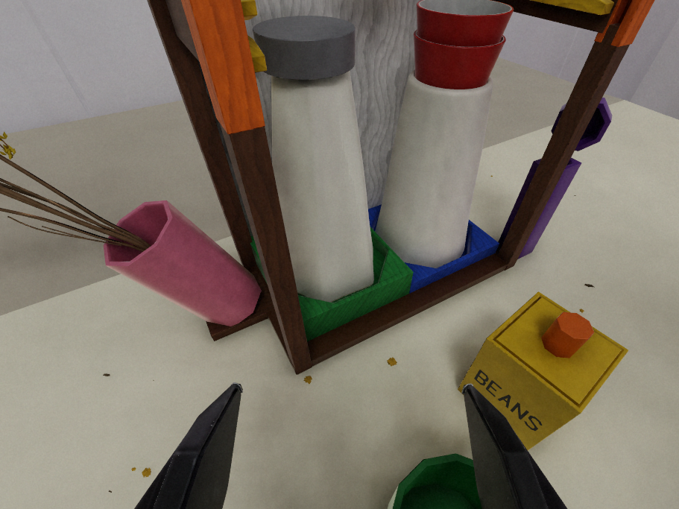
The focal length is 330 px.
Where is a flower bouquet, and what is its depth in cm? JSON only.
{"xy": [125, 236], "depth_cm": 19.7}
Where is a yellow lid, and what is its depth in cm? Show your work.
Pixel: (581, 349)
Endpoints: (535, 373), (581, 316)
Apparent size = √((581 - 535)² + (373 - 316)²) = 73 px
Physical size ≈ 3.7 cm
Depth = focal length · physical size / apparent size = 330 · 3.7 / 73 = 16.7 cm
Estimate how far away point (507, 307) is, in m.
0.28
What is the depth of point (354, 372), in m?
0.24
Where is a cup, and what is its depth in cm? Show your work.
Pixel: (463, 63)
Endpoints: (414, 58), (494, 63)
Apparent size = √((494 - 414)² + (63 - 58)²) = 80 px
Physical size ≈ 4.7 cm
Depth = focal length · physical size / apparent size = 330 · 4.7 / 80 = 19.4 cm
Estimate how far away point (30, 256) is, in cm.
31.1
